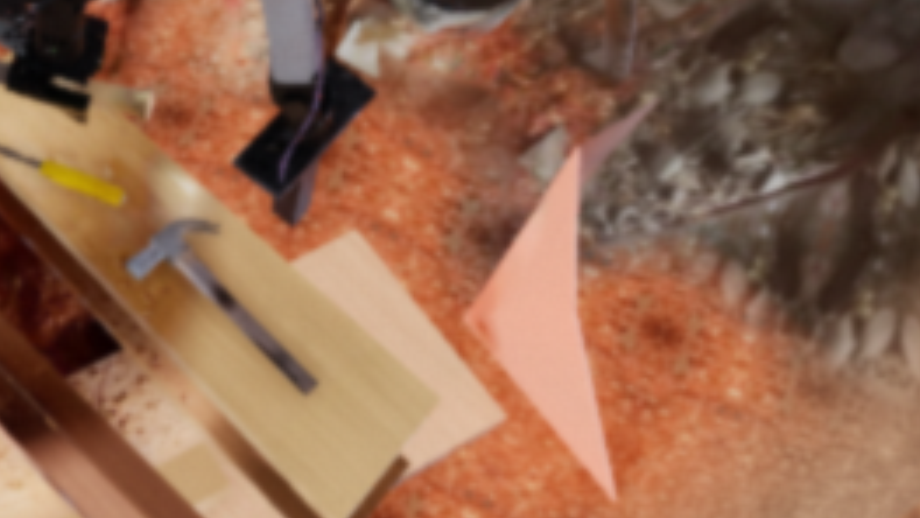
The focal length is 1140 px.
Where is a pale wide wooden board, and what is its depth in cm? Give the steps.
Position in the image: (330, 435)
Edges: (136, 318), (237, 217)
Size in pixels = sqrt((237 - 136)^2 + (318 - 217)^2) = 143 px
Physical size ≈ 19.0 cm
Depth = focal length * physical size / size in pixels = 1140 * 19.0 / 143 = 151.5 cm
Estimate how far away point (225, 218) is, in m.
1.483
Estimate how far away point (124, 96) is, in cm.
148.1
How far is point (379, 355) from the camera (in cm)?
145.3
